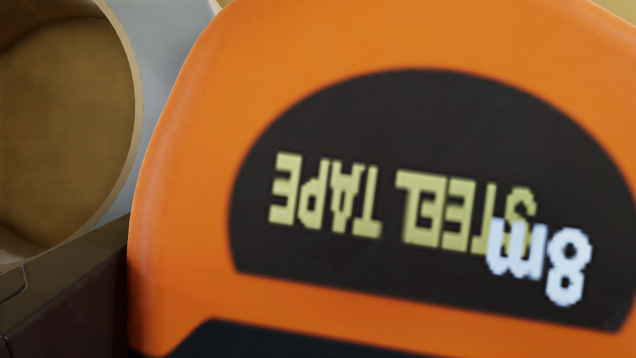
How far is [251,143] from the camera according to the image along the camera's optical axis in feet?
0.256

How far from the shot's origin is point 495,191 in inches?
2.97

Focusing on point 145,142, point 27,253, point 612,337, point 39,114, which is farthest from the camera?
point 39,114

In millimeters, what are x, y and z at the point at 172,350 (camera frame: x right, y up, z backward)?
(-18, -21, -77)

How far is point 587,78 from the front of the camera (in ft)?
0.247

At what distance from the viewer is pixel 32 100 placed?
8.20 inches

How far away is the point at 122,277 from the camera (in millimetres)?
83

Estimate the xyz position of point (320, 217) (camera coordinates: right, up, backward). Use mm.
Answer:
(0, -5, -77)

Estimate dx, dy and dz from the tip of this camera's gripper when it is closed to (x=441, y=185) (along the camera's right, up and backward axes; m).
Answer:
(0.000, 0.007, 0.034)

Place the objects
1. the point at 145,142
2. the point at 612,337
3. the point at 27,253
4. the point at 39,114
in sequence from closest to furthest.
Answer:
1. the point at 612,337
2. the point at 145,142
3. the point at 27,253
4. the point at 39,114

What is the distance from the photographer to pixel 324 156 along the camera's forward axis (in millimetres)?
77

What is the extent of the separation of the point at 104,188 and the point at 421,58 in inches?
6.04

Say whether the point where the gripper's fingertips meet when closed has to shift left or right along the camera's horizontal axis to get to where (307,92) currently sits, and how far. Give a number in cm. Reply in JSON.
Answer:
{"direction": "left", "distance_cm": 1.7}

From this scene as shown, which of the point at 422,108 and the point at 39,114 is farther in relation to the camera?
the point at 39,114

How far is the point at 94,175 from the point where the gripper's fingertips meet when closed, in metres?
0.130

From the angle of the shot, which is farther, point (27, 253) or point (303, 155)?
point (27, 253)

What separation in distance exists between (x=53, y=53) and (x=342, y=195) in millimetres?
165

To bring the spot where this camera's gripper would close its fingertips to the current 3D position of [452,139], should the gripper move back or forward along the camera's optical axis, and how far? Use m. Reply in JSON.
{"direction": "back", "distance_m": 0.034}

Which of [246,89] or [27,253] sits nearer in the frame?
[246,89]

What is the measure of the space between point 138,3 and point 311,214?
101 mm

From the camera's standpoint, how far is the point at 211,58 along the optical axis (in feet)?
0.260

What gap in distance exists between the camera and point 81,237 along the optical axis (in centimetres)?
8.8

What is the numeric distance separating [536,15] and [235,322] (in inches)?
2.05

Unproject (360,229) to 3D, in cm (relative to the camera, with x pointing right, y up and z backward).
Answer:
(0.5, -0.6, -7.6)

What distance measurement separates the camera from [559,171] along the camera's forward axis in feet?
0.246

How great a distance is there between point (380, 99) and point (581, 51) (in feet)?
0.081

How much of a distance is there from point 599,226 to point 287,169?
0.038 meters
